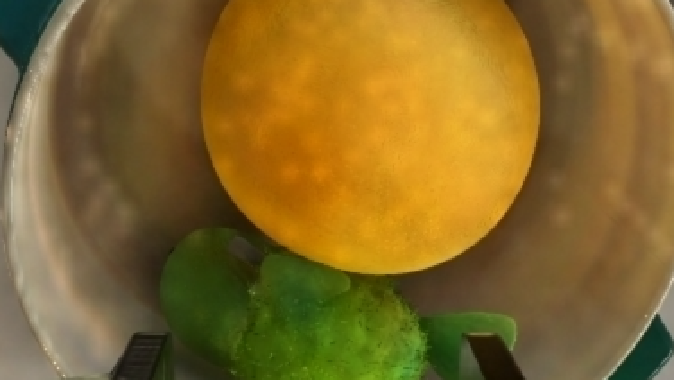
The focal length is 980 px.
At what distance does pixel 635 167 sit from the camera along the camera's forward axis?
197 mm

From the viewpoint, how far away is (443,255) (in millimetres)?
179

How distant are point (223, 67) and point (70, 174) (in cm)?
5.8

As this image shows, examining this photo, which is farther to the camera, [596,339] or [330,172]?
[596,339]

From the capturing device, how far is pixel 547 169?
0.756ft

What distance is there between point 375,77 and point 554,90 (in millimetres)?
80

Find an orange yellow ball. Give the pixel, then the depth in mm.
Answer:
(411, 112), 159 mm

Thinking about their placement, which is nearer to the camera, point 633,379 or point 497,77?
point 497,77

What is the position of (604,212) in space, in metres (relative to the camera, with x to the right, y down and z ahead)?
(0.056, 0.005, 0.207)

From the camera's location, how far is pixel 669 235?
18.5cm

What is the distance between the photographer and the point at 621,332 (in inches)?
7.51

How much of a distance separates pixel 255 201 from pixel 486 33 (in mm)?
50

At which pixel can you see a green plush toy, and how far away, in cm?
(345, 368), 18.3 cm

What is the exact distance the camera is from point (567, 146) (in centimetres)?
22.5

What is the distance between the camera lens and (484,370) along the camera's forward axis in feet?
0.46

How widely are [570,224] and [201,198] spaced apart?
8.3 cm

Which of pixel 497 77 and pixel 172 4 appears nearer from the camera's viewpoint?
pixel 497 77

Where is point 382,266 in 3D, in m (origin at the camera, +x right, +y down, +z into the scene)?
(0.008, 0.014, 0.178)

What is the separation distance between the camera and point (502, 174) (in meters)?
0.17
